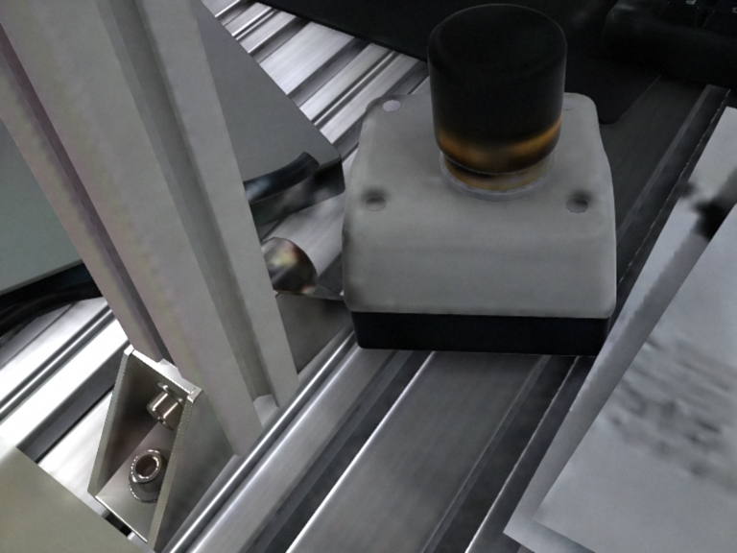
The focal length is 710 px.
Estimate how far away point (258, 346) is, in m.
0.191
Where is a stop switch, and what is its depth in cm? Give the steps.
Position in the image: (516, 182)
Edges: (478, 5), (478, 353)
Size in the image = 353 - 5 = 348 px
Real size ~ 10.1 cm
Distance = focal length * real size / size in the image = 710 * 10.1 / 348 = 20.6 cm
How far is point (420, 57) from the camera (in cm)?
33.2
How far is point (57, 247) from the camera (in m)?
0.245
